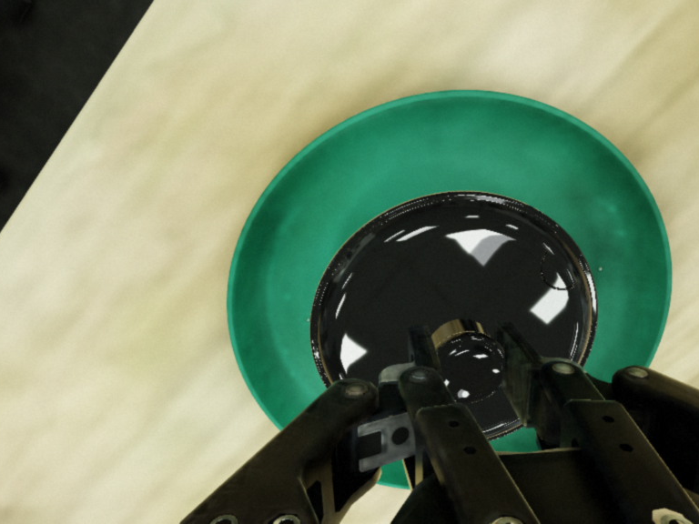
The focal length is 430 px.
From where the camera sits, does the point at (676, 345) lie nearer than the point at (420, 521)? (Y/N)
Answer: N
Check whether the point at (14, 120) lies at a greater depth than the point at (202, 440). (Y/N)
Answer: Y
Give me the range from the camera to the point at (86, 277). [millimeters] Reply in plain English.
Answer: The point at (86, 277) sits about 203 millimeters away.
